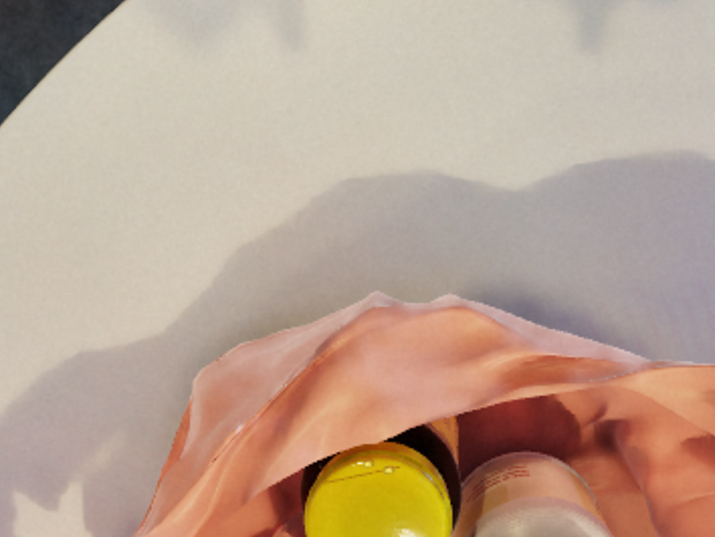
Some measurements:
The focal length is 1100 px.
Q: How far is the point at x=241, y=495 away from the point at x=711, y=128? (Unit: cm) Round it. Answer in a sentence.
A: My estimate is 21 centimetres.
Q: I want the depth gap: how far behind the point at x=241, y=495 is the point at x=295, y=180? (Unit: cm) Round it. Answer in a sentence.
A: The point at x=295, y=180 sits 11 centimetres further back.
Q: Please give distance of the point at x=651, y=89 from the point at x=366, y=103. (Unit: cm) Round it. Answer in a sentence.
A: I'd say 10 centimetres.
Q: Checking: how far is the point at x=635, y=198 from the point at x=295, y=180? (Unit: cm) Round it. Answer in a sentence.
A: I get 12 centimetres.
Q: does the camera sit more than 15 centimetres from the point at x=235, y=457
A: yes
